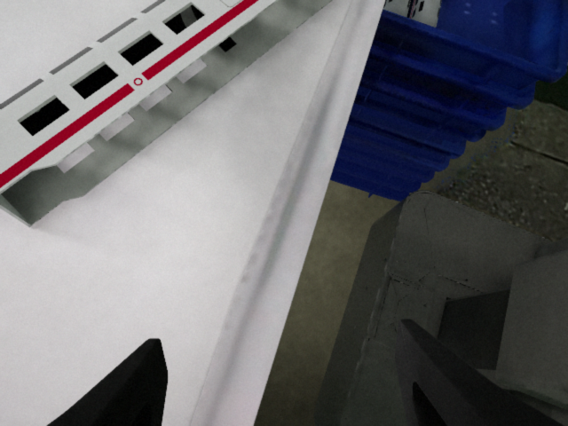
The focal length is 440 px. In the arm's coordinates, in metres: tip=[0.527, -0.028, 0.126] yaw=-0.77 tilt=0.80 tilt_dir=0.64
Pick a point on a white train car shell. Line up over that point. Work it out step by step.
White train car shell: at (86, 107)
Spot straight below the gripper: (252, 346)
Offset right in the picture ≈ -0.062 m
Offset up in the picture ≈ 0.084 m
Picture right, in the arm's axes = (cos(yaw), sin(yaw)) = (cos(-0.77), sin(-0.77)) = (0.718, -0.696)
Picture up, in the arm's axes = (-sin(yaw), cos(yaw)) = (0.696, 0.718)
Move = offset right * picture right + offset up * picture up = -0.062 * (0.718, -0.696) + 0.084 * (0.696, 0.718) = (0.014, 0.103) m
Goal = tip + move = (0.527, -0.028) + (0.014, 0.103) = (0.541, 0.075) m
Length of the move = sqrt(0.014^2 + 0.103^2) = 0.104 m
Lined up already (within 0.02 m)? 0.104 >= 0.02, so no
